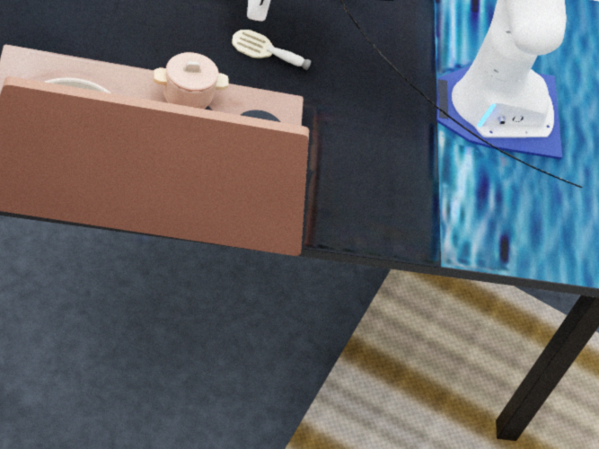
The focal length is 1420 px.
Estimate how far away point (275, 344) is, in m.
3.346
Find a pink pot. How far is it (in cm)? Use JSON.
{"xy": [176, 92], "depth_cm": 266.6}
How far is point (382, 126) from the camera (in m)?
2.874
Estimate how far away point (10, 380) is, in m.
3.117
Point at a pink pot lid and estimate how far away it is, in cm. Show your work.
Position in the image: (189, 74)
Endpoints: (166, 72), (218, 72)
Apparent span = 218 - 166 = 52 px
Real span: about 9.8 cm
Depth = focal length * real span / apparent span = 1420 * 9.8 / 52 = 267.6 cm
